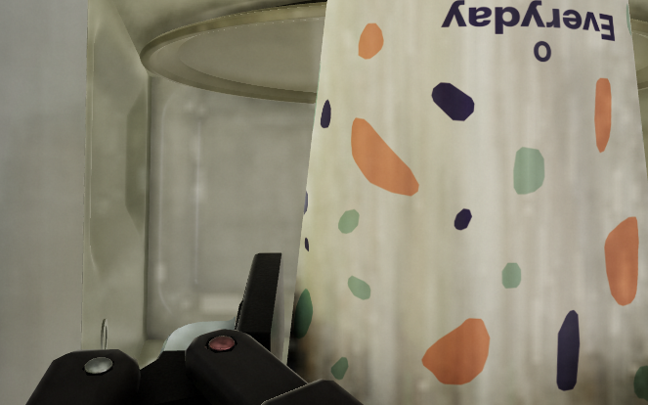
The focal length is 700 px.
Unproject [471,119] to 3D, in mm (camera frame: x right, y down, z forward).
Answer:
(24, -13, 114)

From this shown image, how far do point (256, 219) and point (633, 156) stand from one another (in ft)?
1.445

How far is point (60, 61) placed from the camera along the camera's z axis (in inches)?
8.95

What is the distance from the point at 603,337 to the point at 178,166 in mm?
441

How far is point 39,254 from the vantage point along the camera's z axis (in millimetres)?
228

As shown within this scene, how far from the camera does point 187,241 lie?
53.6cm

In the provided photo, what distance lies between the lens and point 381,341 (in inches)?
4.61

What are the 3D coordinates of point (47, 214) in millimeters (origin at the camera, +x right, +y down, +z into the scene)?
(-91, 4, 228)

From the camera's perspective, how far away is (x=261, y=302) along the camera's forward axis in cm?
13.0

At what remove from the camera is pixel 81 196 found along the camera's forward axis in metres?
0.230

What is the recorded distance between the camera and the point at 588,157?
0.381 ft

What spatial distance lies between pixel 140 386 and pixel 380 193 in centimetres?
5.0

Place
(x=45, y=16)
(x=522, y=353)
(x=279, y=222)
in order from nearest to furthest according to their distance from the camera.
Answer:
(x=522, y=353) → (x=45, y=16) → (x=279, y=222)

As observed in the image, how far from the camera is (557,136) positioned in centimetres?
11.4

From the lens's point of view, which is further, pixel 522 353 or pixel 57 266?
pixel 57 266

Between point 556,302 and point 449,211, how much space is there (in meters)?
0.022

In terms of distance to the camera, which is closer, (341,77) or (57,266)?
(341,77)

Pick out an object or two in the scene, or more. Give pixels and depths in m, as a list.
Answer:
- microwave turntable (253, 56): 0.385 m
